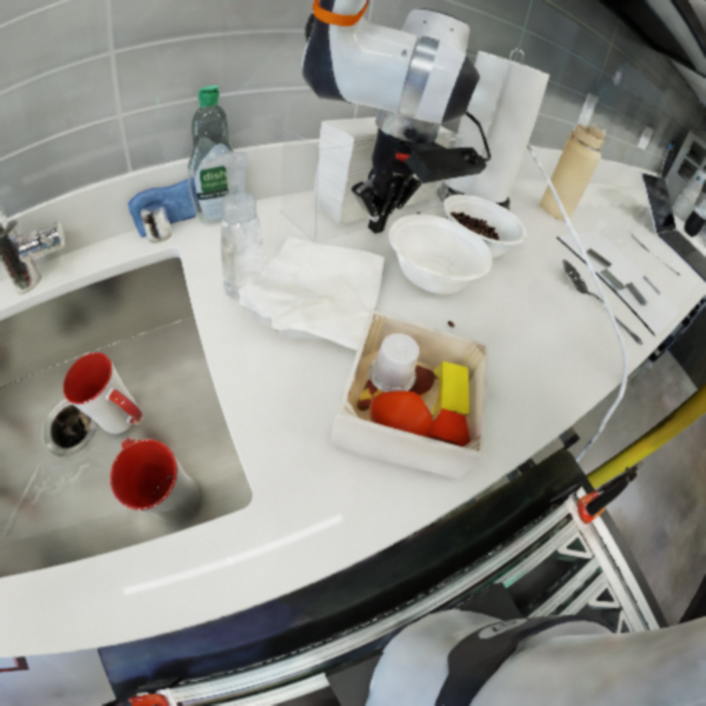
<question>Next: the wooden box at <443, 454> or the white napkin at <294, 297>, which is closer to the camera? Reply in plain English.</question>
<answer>The wooden box is nearer the lens.</answer>
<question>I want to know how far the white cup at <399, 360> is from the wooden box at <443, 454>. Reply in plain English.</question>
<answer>The distance is about 3.8 in.</answer>
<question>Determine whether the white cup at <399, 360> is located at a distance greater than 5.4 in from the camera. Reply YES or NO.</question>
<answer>YES</answer>
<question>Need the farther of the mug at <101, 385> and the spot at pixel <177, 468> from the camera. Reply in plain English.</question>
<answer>The mug at <101, 385>, it's more distant.</answer>
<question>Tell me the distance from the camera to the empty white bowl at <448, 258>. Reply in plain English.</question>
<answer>21.5 in or so.</answer>
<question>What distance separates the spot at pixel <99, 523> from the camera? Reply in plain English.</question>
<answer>15.3 in, roughly.</answer>
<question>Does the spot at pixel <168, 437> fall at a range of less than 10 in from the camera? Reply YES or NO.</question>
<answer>NO</answer>
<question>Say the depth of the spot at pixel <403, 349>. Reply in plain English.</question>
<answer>The spot at pixel <403, 349> sits about 13.8 in away.</answer>
